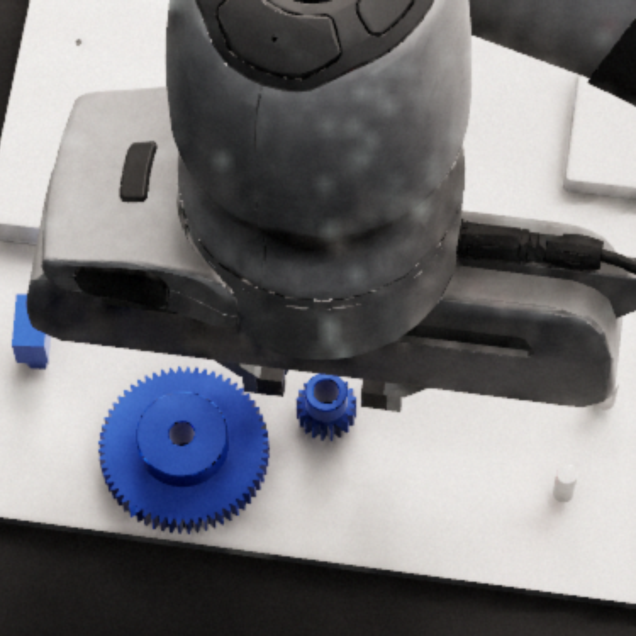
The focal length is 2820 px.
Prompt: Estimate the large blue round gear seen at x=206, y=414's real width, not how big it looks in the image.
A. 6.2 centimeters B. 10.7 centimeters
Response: A.

